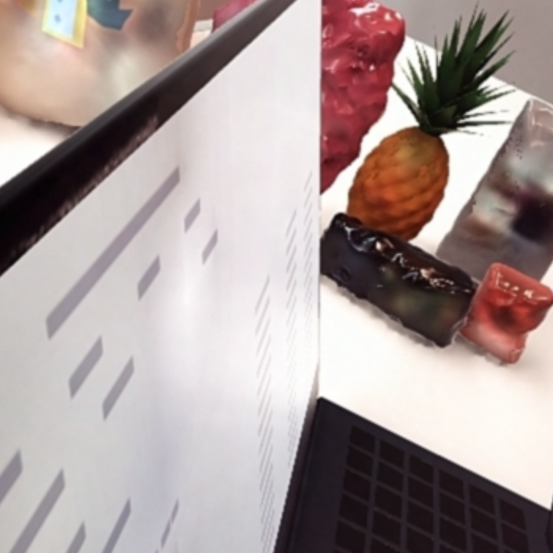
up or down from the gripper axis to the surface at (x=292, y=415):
down
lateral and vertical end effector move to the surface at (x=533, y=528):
right 0.194 meters, then down 0.239 meters
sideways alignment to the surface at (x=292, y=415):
right 0.049 meters
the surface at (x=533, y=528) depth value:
0.419 meters
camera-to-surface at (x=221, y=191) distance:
0.198 meters
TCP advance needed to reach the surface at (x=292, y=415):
0.210 meters
